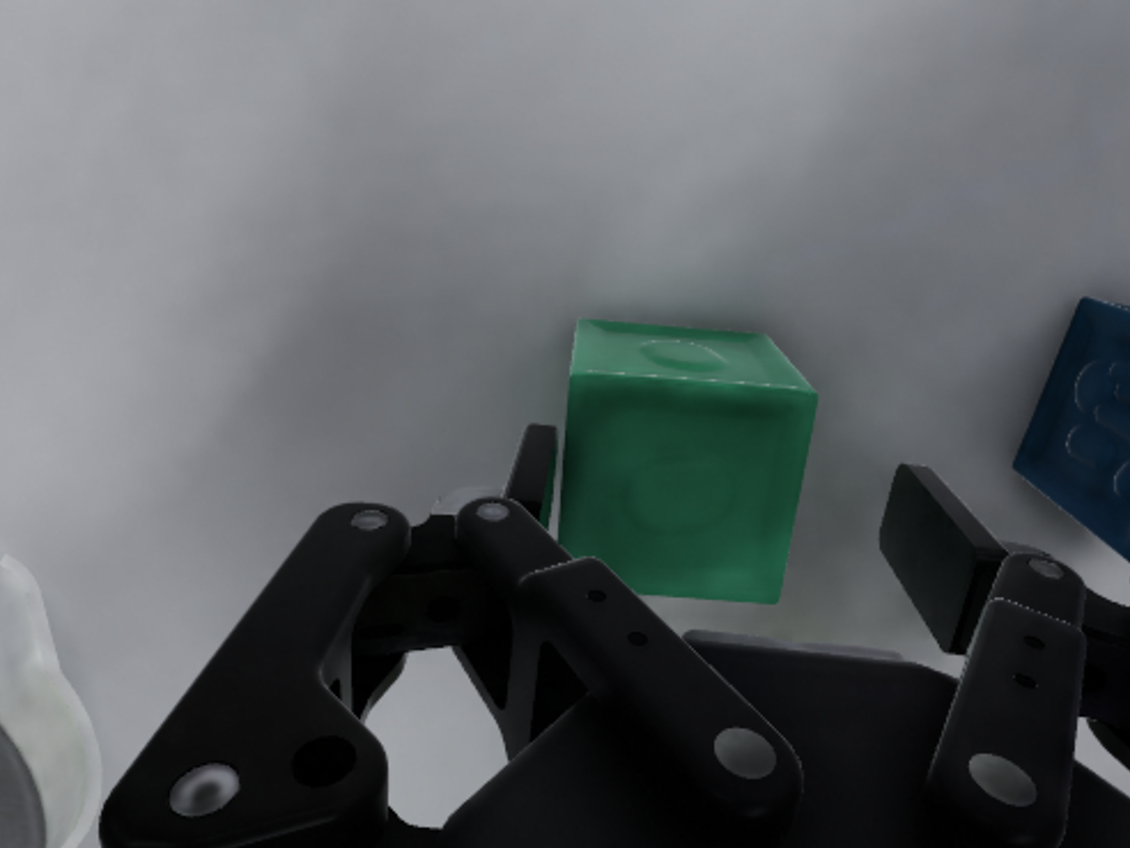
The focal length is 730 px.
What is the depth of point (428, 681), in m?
0.247
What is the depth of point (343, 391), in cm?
21.2
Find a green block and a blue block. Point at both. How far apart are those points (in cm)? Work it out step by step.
Green block: at (726, 488), depth ≈ 16.3 cm
Blue block: at (1115, 456), depth ≈ 18.2 cm
Offset across the image ≈ 10.0 cm
Depth offset = 18.2 - 16.3 = 1.9 cm
Distance = √(offset across the image² + depth offset²) = √(10.0² + 1.9²) = 10.2 cm
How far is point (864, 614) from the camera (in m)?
0.238
